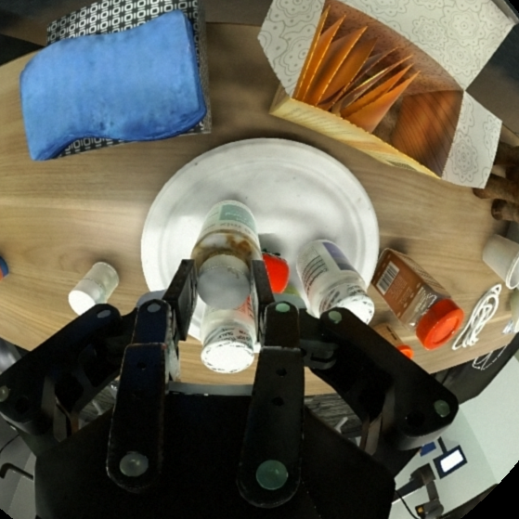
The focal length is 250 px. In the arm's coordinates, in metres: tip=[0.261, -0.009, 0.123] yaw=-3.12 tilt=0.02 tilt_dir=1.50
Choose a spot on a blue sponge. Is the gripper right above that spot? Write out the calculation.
Blue sponge: pixel (111, 92)
Going straight down, the gripper lands at: (228, 222)
Error right in the picture ≈ -0.058 m
Error up in the picture ≈ 0.098 m
Picture right, in the arm's axes = (cos(yaw), sin(yaw)) = (cos(-3.12), sin(-3.12)) = (-1.000, -0.022)
Picture up, in the arm's axes = (-sin(yaw), cos(yaw)) = (0.022, -1.000)
Move = error right × picture right + error up × picture up = -0.058 × (-1.000, -0.022) + 0.098 × (0.022, -1.000) = (0.060, -0.097) m
Goal = tip + move = (0.261, -0.009) + (0.060, -0.097) = (0.321, -0.106) m
Distance to move = √(0.060² + (-0.097)²) = 0.114 m
Lined up (within 0.02 m)? 0.114 ≥ 0.02, so no
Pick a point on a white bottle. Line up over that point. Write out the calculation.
White bottle: pixel (318, 265)
Going straight down, the gripper lands at: (228, 222)
Error right in the picture ≈ 0.071 m
Error up in the picture ≈ -0.024 m
Picture right, in the arm's axes = (cos(yaw), sin(yaw)) = (cos(-3.12), sin(-3.12)) = (-1.000, -0.022)
Picture up, in the arm's axes = (-sin(yaw), cos(yaw)) = (0.022, -1.000)
Move = error right × picture right + error up × picture up = 0.071 × (-1.000, -0.022) + (-0.024) × (0.022, -1.000) = (-0.072, 0.022) m
Goal = tip + move = (0.261, -0.009) + (-0.072, 0.022) = (0.189, 0.013) m
Distance to move = √((-0.072)² + 0.022²) = 0.075 m
Lined up before moving (within 0.02 m)? 0.075 ≥ 0.02, so no
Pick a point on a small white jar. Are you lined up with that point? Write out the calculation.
Small white jar: pixel (98, 269)
Going straight down, the gripper lands at: (228, 222)
Error right in the picture ≈ -0.131 m
Error up in the picture ≈ -0.046 m
Picture right, in the arm's axes = (cos(yaw), sin(yaw)) = (cos(-3.12), sin(-3.12)) = (-1.000, -0.022)
Picture up, in the arm's axes = (-sin(yaw), cos(yaw)) = (0.022, -1.000)
Move = error right × picture right + error up × picture up = -0.131 × (-1.000, -0.022) + (-0.046) × (0.022, -1.000) = (0.130, 0.049) m
Goal = tip + move = (0.261, -0.009) + (0.130, 0.049) = (0.391, 0.040) m
Distance to move = √(0.130² + 0.049²) = 0.139 m
Lined up (within 0.02 m)? 0.139 ≥ 0.02, so no
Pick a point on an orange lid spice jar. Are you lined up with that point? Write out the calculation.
Orange lid spice jar: pixel (415, 298)
Going straight down, the gripper lands at: (228, 222)
Error right in the picture ≈ 0.153 m
Error up in the picture ≈ -0.040 m
Picture right, in the arm's axes = (cos(yaw), sin(yaw)) = (cos(-3.12), sin(-3.12)) = (-1.000, -0.022)
Picture up, in the arm's axes = (-sin(yaw), cos(yaw)) = (0.022, -1.000)
Move = error right × picture right + error up × picture up = 0.153 × (-1.000, -0.022) + (-0.040) × (0.022, -1.000) = (-0.154, 0.037) m
Goal = tip + move = (0.261, -0.009) + (-0.154, 0.037) = (0.107, 0.028) m
Distance to move = √((-0.154)² + 0.037²) = 0.158 m
Lined up (within 0.02 m)? 0.158 ≥ 0.02, so no
